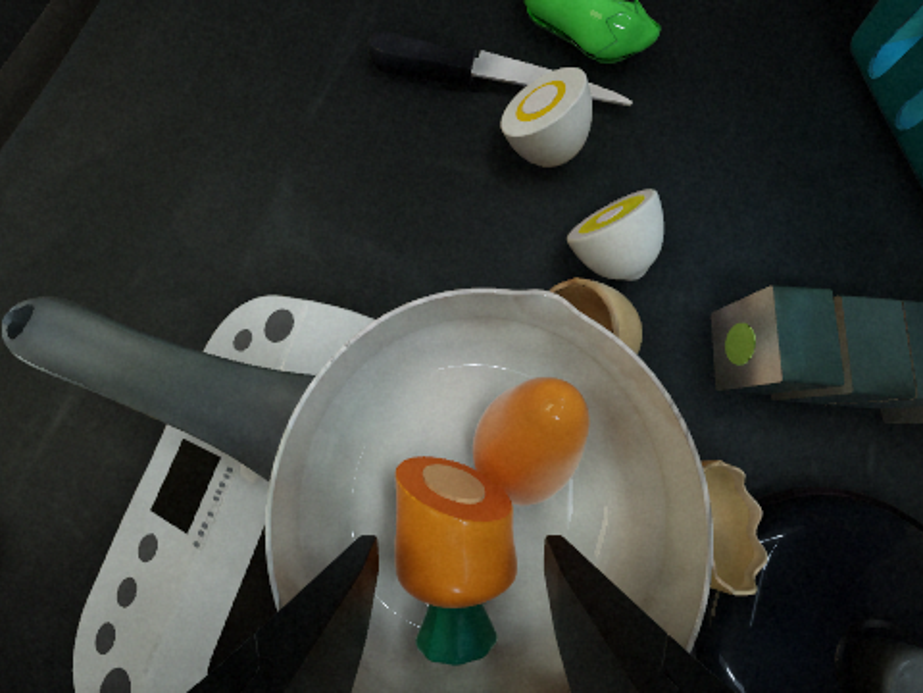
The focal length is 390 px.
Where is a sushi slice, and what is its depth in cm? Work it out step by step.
Pixel: (877, 372)
Endpoints: (843, 296), (843, 402)
Apparent size = 402 - 296 = 106 px
Actual size: about 3.9 cm
Depth = focal length * actual size / apparent size = 390 * 3.9 / 106 = 14.3 cm
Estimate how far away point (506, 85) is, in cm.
20.5
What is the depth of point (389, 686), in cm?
10.5
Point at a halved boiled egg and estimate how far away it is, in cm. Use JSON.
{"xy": [539, 116], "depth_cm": 16.6}
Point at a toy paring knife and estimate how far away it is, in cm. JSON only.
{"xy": [460, 70], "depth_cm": 19.4}
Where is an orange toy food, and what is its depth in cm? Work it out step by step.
Pixel: (460, 528)
Endpoints: (394, 561), (517, 561)
Apparent size = 517 - 394 = 123 px
Actual size: about 3.2 cm
Depth = focal length * actual size / apparent size = 390 * 3.2 / 123 = 10.1 cm
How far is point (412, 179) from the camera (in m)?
0.194
